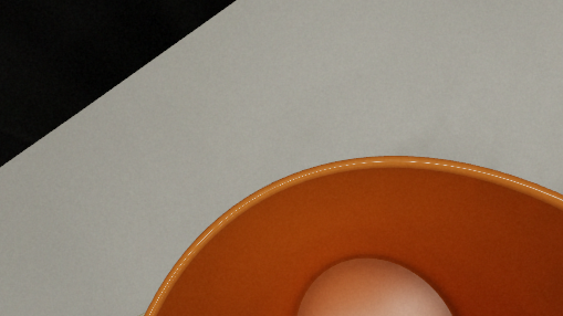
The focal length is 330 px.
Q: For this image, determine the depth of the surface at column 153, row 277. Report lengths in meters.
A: 0.259
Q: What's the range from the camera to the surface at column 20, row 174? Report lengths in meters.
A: 0.319
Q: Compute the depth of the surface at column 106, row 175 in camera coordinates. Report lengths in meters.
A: 0.297
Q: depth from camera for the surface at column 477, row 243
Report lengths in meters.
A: 0.067
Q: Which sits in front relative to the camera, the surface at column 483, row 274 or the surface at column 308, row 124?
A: surface at column 483, row 274
